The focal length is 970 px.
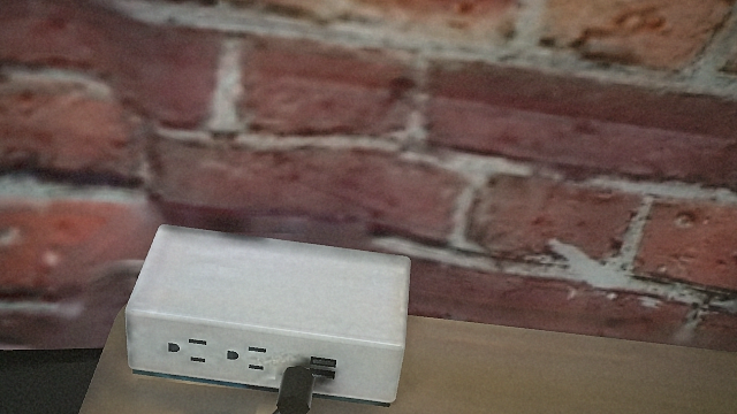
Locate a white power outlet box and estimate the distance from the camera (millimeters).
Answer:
(263,309), 489 millimeters

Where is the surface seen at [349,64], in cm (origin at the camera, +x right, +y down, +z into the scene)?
(-0.9, -7.0, 47.9)

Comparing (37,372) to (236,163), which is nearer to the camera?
(236,163)

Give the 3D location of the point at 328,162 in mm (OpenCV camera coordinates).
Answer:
(-21, -24, 525)

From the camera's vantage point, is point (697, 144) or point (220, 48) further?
point (697, 144)

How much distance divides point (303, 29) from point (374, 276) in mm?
138

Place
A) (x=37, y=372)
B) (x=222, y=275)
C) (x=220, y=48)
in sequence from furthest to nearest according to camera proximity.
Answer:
(x=37, y=372)
(x=222, y=275)
(x=220, y=48)

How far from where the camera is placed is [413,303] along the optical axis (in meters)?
0.59

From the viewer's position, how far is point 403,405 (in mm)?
511

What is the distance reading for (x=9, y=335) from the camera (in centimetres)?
57.3

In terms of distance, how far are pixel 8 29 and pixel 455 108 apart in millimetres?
231

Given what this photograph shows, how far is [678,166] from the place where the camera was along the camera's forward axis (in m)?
0.51

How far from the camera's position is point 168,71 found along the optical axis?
0.48 metres

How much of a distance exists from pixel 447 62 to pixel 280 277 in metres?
0.14

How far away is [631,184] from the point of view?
0.52 metres

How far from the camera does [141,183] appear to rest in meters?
0.54

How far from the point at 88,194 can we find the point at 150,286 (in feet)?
0.27

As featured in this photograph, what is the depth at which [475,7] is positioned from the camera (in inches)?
17.77
